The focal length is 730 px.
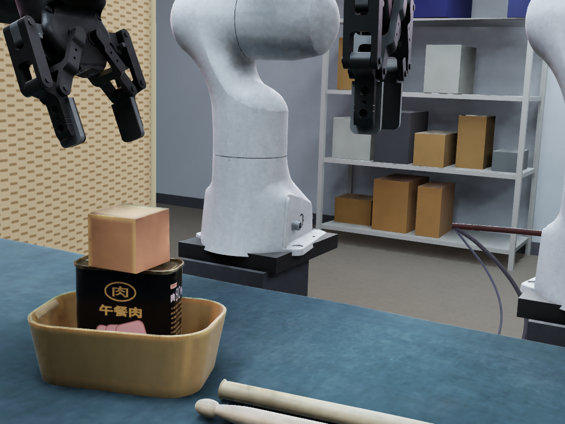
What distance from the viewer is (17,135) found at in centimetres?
151.4

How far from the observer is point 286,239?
3.471ft

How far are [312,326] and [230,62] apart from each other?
1.386 ft

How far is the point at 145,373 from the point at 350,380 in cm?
18.4

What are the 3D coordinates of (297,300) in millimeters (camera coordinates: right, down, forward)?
(19, 108, 890)

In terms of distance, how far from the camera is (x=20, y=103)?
151.3 centimetres

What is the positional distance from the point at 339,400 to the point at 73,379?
22.7 cm

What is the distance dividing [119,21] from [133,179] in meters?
0.398

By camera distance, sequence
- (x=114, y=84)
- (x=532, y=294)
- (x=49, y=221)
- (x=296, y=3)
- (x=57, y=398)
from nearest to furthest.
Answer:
(x=57, y=398)
(x=532, y=294)
(x=296, y=3)
(x=49, y=221)
(x=114, y=84)

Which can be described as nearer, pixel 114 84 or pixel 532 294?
pixel 532 294

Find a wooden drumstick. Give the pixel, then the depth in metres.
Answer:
(234, 388), 0.600 metres

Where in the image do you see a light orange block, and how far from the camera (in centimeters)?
[111, 230], 61.8 centimeters

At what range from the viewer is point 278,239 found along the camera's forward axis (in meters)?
1.051

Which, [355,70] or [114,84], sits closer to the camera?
[355,70]

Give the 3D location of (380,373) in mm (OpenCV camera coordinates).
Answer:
(91, 150, 676)

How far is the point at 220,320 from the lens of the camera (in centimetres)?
65.0

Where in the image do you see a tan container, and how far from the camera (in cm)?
[146,355], 59.9 cm

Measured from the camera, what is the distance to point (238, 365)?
685 mm

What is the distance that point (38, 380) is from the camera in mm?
637

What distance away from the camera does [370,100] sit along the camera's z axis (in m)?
0.511
